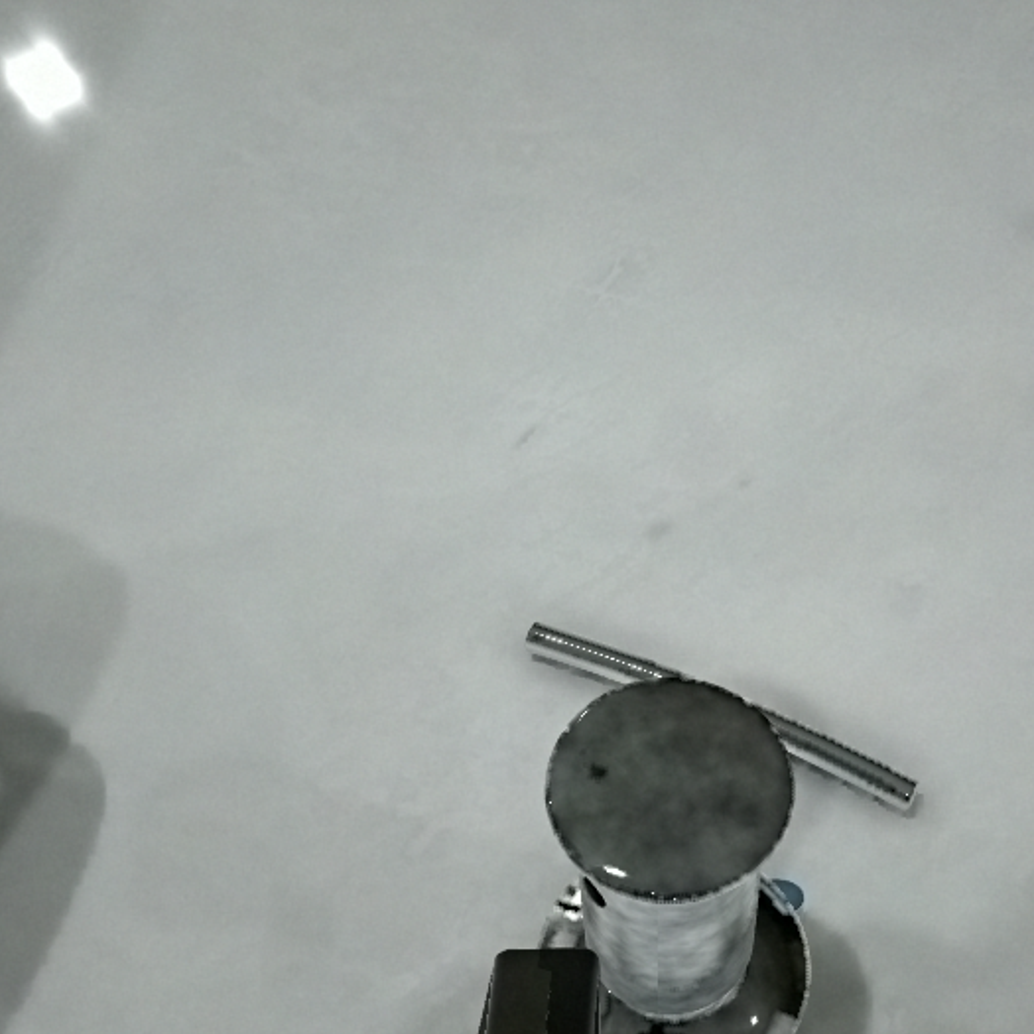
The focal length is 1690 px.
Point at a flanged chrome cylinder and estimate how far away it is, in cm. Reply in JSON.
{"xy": [688, 800], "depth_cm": 25.2}
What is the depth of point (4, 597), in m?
0.367
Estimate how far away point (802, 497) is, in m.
0.379
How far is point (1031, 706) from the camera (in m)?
0.350
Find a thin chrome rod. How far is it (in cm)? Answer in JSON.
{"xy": [806, 749], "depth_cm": 33.8}
